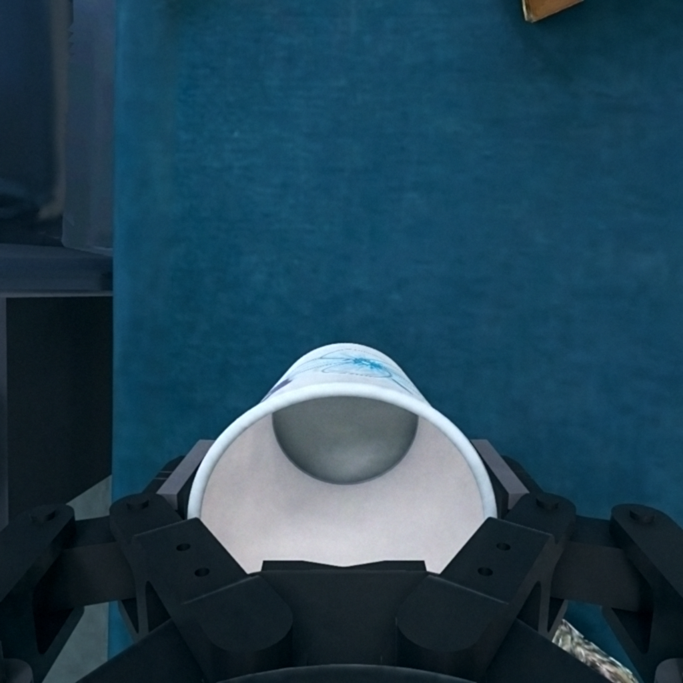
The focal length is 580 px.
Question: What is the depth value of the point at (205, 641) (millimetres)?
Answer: About 79 millimetres.

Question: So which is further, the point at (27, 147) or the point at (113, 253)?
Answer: The point at (27, 147).

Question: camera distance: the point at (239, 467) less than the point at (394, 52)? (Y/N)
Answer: Y.

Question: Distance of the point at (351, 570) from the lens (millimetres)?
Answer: About 107 millimetres.

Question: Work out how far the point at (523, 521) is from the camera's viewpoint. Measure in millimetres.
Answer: About 122 millimetres.

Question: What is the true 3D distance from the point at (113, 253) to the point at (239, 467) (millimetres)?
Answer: About 190 millimetres.

